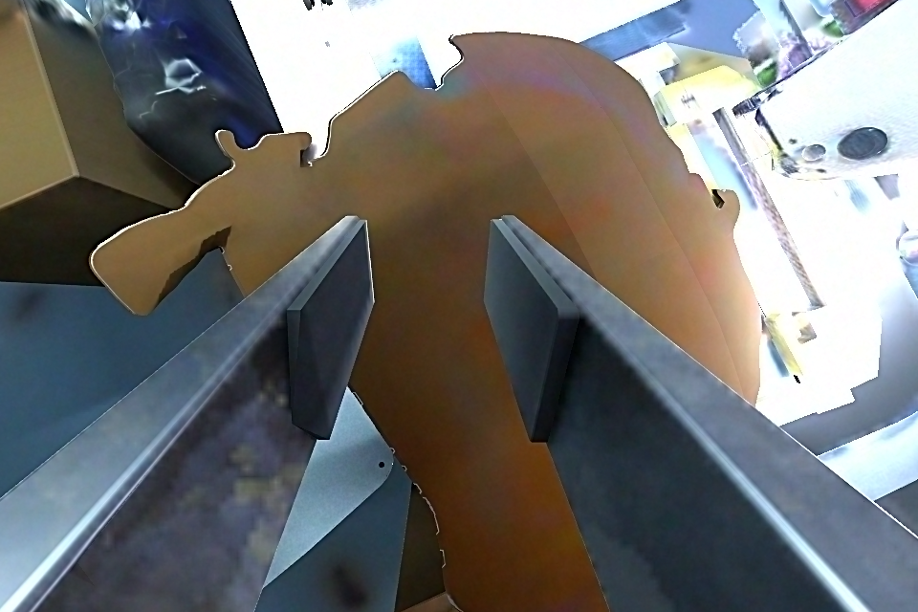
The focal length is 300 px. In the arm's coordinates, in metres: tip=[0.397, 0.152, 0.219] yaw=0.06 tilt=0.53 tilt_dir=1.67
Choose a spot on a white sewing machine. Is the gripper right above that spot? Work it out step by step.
White sewing machine: at (838, 78)
Where the gripper would land: (433, 287)
Gap right in the picture ~ 0.234 m
Gap up in the picture ~ 0.115 m
Picture right, in the arm's axes = (cos(yaw), sin(yaw)) = (cos(0.06), sin(0.06)) = (0.998, 0.060)
Picture up, in the arm's axes = (-sin(yaw), cos(yaw)) = (-0.060, 0.998)
Move = gap right * picture right + gap up * picture up = 0.234 * (0.998, 0.060) + 0.115 * (-0.060, 0.998) = (0.227, 0.129) m
Target = tip + move = (0.397, 0.152) + (0.227, 0.129) = (0.624, 0.281) m
Length of the move = sqrt(0.227**2 + 0.129**2) = 0.261 m
Lined up (within 0.02 m)? 0.261 >= 0.02, so no
